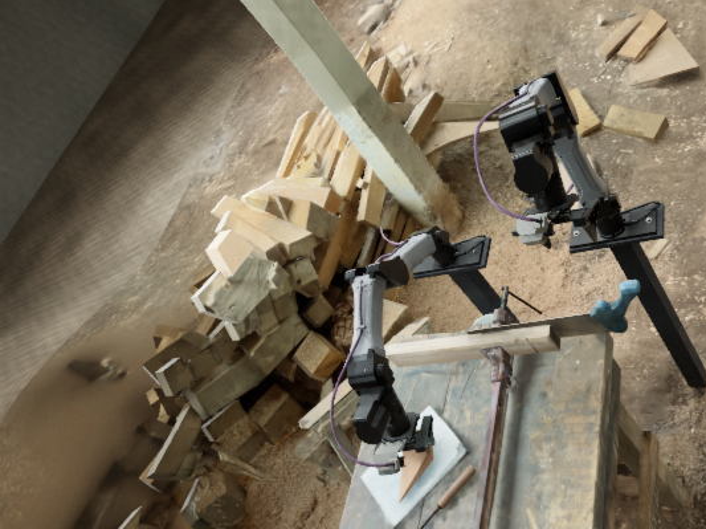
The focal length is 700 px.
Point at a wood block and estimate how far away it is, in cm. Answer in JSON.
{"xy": [231, 243], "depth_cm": 191.8}
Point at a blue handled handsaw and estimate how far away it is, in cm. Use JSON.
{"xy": [575, 325], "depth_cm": 145.3}
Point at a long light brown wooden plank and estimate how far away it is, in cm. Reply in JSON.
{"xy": [533, 344], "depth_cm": 149.0}
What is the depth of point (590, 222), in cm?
125.7
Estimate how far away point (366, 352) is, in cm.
143.5
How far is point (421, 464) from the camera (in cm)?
154.2
